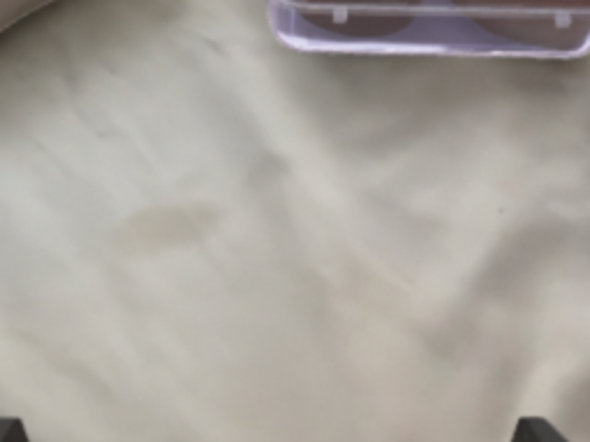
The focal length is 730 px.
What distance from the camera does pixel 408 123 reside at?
27.1 cm

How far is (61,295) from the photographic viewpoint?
0.758 ft

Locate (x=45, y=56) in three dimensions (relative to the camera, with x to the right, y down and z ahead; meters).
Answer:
(-0.098, -0.064, 0.286)

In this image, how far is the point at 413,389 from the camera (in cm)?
21.8

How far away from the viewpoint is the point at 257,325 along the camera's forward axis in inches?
8.98

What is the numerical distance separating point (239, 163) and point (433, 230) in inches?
2.81

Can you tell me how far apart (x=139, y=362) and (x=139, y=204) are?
5.7 centimetres

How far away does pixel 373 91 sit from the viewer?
0.915 ft

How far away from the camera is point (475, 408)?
21.6 centimetres

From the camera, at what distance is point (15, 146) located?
0.861 feet

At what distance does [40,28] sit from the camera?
0.292 meters

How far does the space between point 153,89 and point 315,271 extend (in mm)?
98

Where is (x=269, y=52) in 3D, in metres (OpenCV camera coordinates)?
(-0.010, -0.065, 0.289)

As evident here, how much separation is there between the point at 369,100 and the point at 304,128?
1.08 inches

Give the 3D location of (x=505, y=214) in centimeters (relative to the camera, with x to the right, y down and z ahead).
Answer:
(7.1, -0.2, 25.0)

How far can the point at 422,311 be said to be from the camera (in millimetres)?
231
